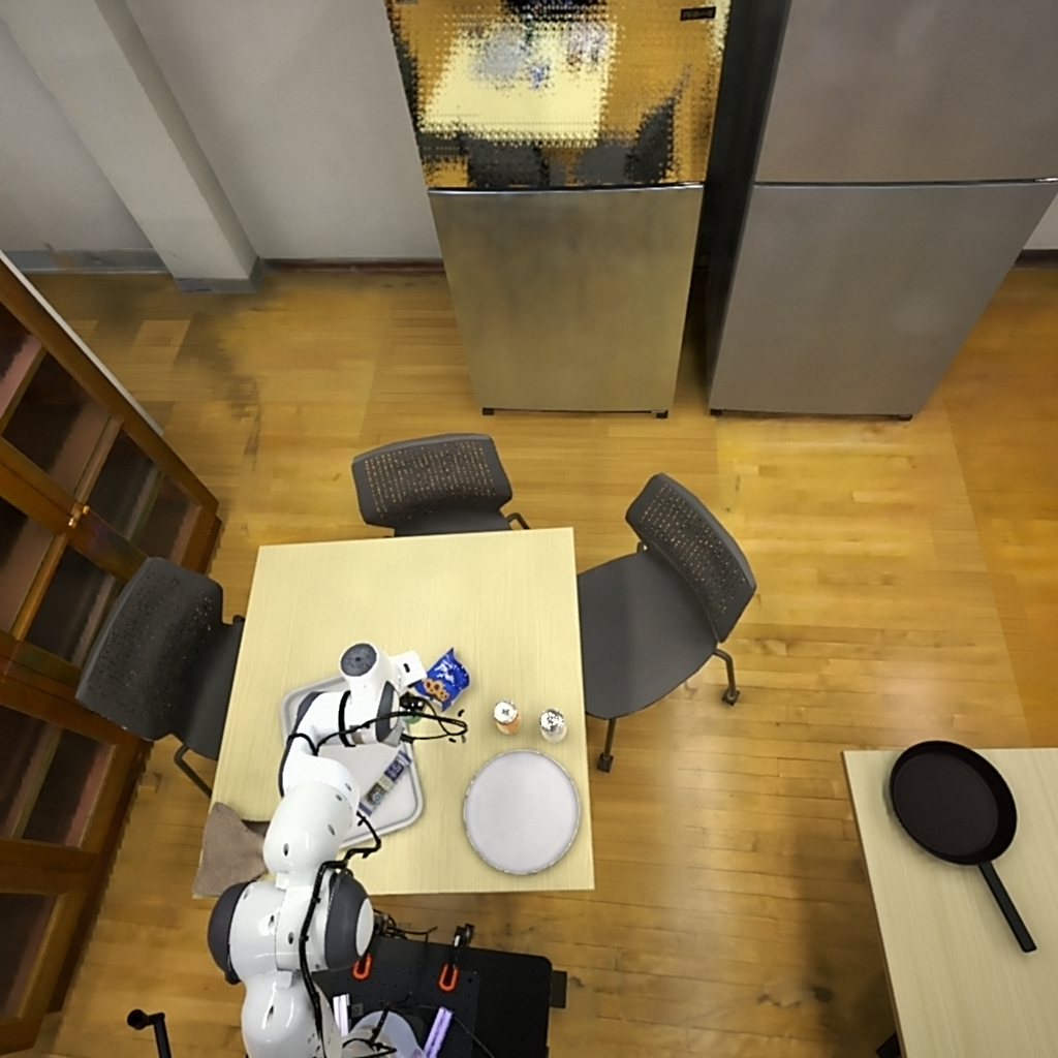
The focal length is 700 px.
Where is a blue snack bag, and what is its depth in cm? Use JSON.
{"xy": [436, 685], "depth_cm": 171.2}
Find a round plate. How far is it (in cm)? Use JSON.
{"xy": [519, 797], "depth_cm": 161.7}
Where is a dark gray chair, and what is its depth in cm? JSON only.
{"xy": [205, 675], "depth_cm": 212.7}
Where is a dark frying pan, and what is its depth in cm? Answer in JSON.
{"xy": [937, 780], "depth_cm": 155.7}
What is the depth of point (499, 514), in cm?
229.7
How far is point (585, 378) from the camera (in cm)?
276.5
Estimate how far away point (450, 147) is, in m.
1.988
